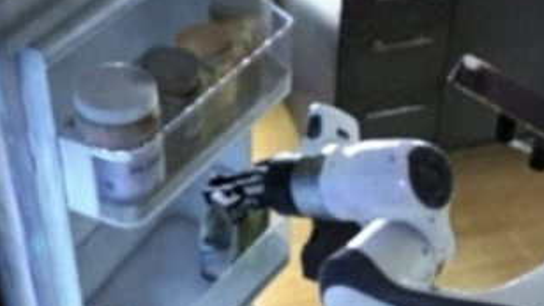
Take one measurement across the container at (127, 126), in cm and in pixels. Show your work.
Physical span: about 8.4 cm
Opposite edges: (77, 130), (160, 125)
Apparent span = sqrt((160 - 77)^2 + (130 - 125)^2) = 83 px
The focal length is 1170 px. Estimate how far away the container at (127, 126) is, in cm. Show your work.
Depth = focal length * physical span / apparent span = 1170 * 8.4 / 83 = 118.4 cm
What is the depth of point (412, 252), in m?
1.27
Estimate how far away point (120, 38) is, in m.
1.42
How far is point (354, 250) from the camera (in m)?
1.26
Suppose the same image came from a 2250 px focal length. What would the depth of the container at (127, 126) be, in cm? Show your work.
Depth = focal length * physical span / apparent span = 2250 * 8.4 / 83 = 227.7 cm
